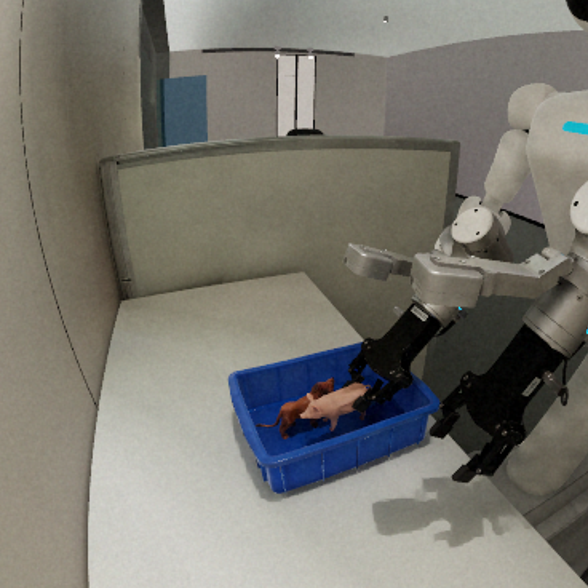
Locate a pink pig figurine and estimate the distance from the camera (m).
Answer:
(342, 397), 0.459 m

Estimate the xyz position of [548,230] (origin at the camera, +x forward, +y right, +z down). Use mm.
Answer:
(568, 448, -120)

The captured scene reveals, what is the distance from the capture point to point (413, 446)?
0.473 m

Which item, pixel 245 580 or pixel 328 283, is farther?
pixel 328 283

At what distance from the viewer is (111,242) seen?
895mm

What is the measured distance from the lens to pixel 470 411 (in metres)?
0.314

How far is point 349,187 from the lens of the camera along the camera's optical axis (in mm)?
988

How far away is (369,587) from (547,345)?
292mm

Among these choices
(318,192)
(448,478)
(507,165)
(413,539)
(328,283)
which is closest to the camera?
(413,539)

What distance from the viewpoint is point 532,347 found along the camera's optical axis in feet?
0.901

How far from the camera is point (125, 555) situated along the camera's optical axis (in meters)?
0.339

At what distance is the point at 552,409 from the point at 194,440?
2.942ft

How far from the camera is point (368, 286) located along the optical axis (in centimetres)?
113.7

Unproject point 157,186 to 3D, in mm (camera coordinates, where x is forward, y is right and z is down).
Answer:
(857, -331, -255)

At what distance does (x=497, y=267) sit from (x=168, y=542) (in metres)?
0.436

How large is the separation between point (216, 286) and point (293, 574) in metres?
0.760

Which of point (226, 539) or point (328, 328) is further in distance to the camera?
point (328, 328)

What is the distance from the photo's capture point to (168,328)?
80.5 cm
